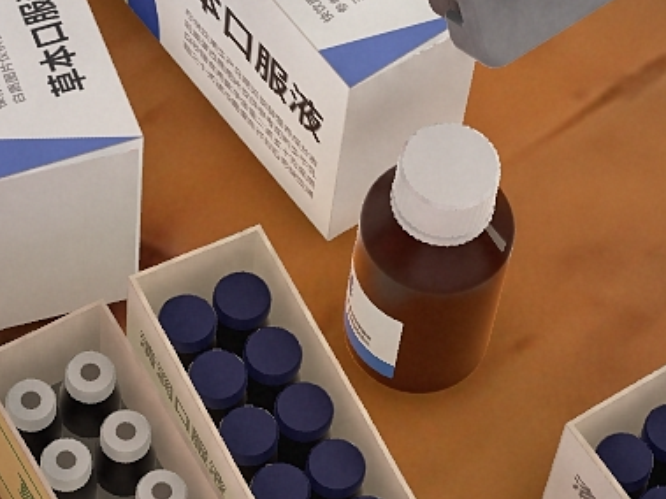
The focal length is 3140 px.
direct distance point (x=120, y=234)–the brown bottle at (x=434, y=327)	0.09 meters.
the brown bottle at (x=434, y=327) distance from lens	0.87 meters.
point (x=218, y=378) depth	0.84 meters.
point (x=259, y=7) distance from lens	0.88 meters.
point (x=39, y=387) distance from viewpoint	0.85 meters.
